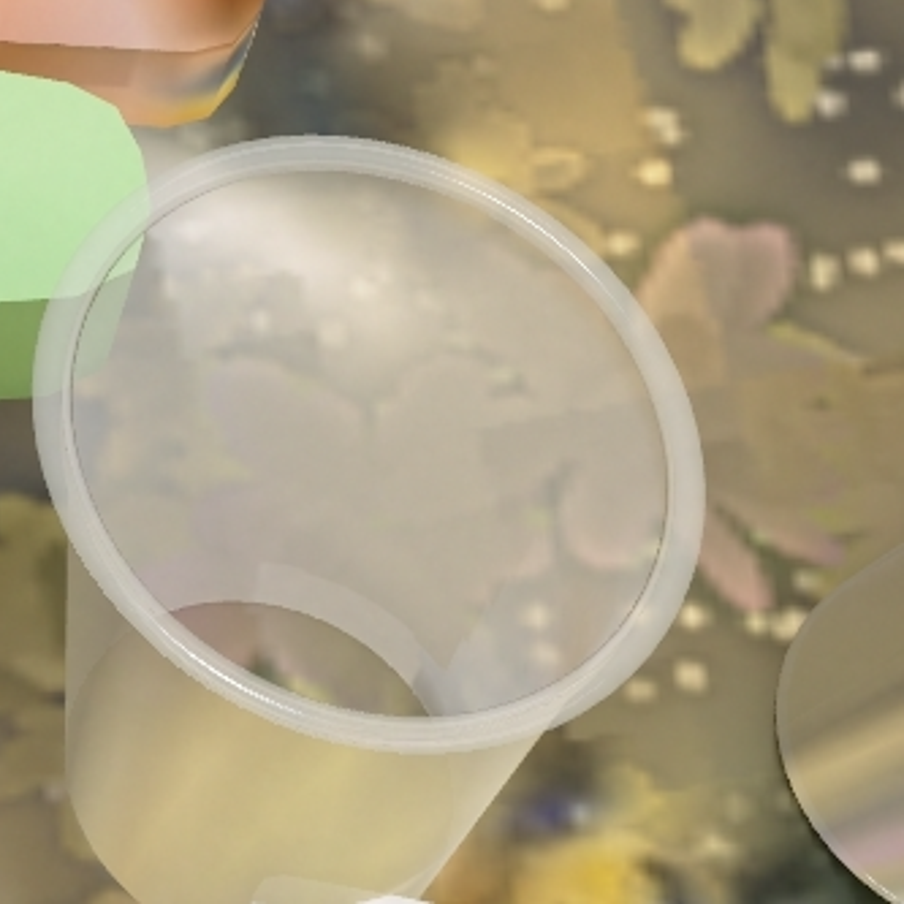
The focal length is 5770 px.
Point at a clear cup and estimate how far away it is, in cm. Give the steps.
Position in the image: (313, 441)
Edges: (68, 544), (705, 485)
Size in pixels = sqrt((705 - 68)^2 + (544 - 485)^2) = 640 px
Actual size: about 6.5 cm
Depth = focal length * actual size / size in pixels = 5770 * 6.5 / 640 = 58.6 cm
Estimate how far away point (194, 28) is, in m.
0.678
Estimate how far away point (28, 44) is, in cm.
67.6
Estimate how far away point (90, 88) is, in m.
0.686
